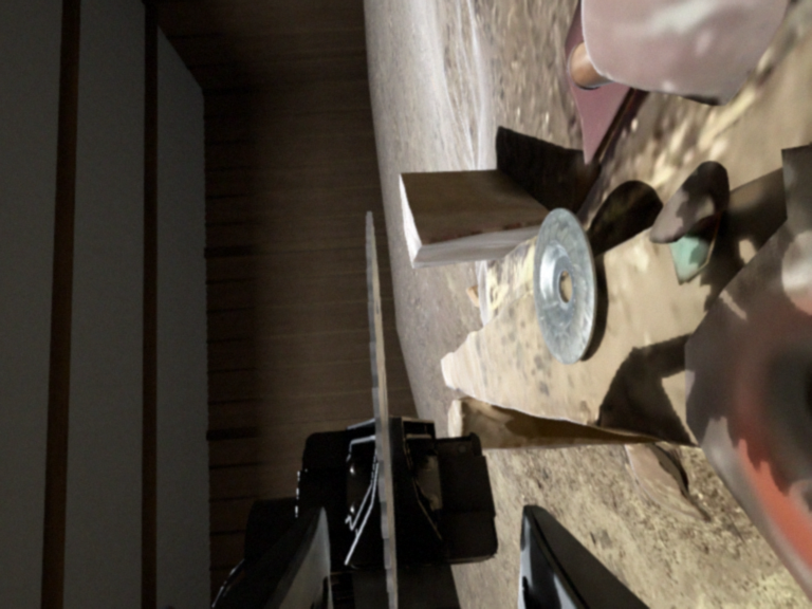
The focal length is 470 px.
Does the brown wooden block surpass 8.6 cm in width?
Answer: Yes.
For the log: distance between the circular saw blade at column 382, row 458 and the brown wooden block at column 436, row 231? Answer in centimeters. A rough figure will do.
Answer: Approximately 27 cm.
